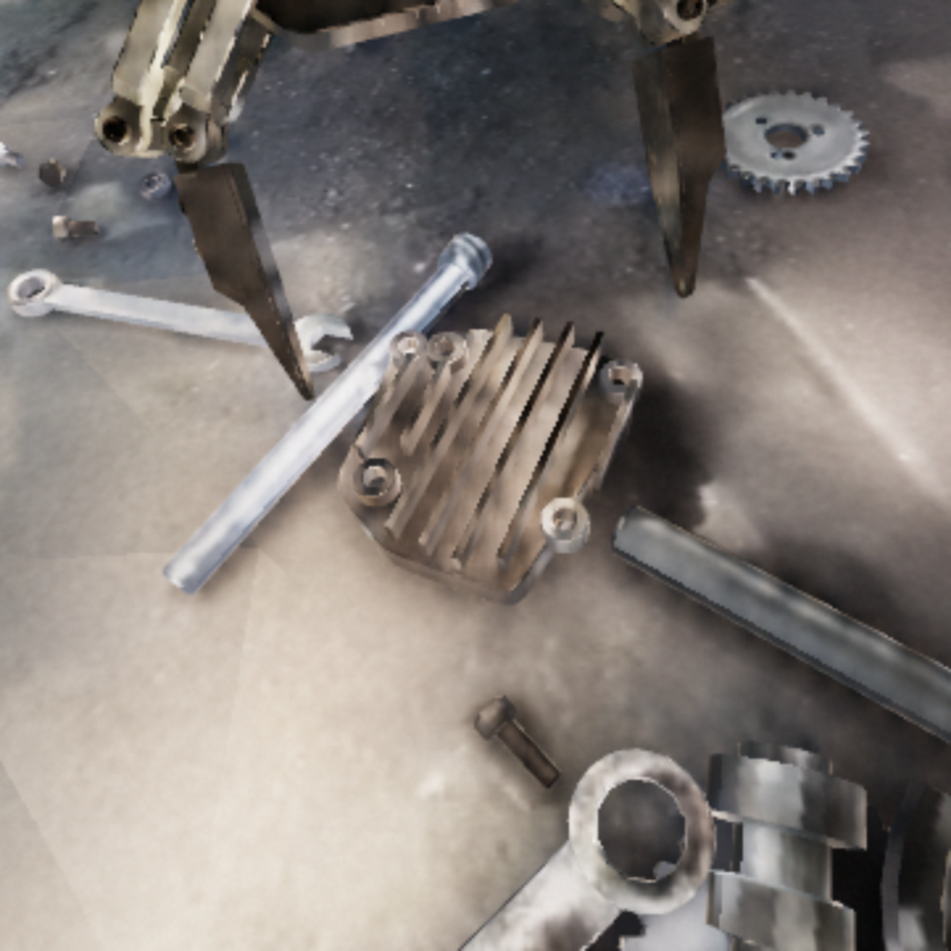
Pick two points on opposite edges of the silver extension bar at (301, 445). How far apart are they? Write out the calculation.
Actual span: about 15.0 cm
Endpoints: (177, 587), (481, 242)
Span in the image = sqrt((481 - 177)^2 + (587 - 242)^2) = 460 px
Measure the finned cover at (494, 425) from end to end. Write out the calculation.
Actual span: about 8.8 cm
Endpoints: (434, 582), (537, 316)
Span in the image = sqrt((537 - 434)^2 + (582 - 316)^2) = 285 px
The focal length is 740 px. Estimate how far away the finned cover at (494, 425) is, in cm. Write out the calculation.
Depth = focal length * actual span / span in the image = 740 * 8.8 / 285 = 22.8 cm
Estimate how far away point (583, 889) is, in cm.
14.0
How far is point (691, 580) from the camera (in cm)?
19.1
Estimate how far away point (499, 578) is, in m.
0.195
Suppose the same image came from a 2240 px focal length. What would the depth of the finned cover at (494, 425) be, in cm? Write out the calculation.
Depth = focal length * actual span / span in the image = 2240 * 8.8 / 285 = 69.2 cm
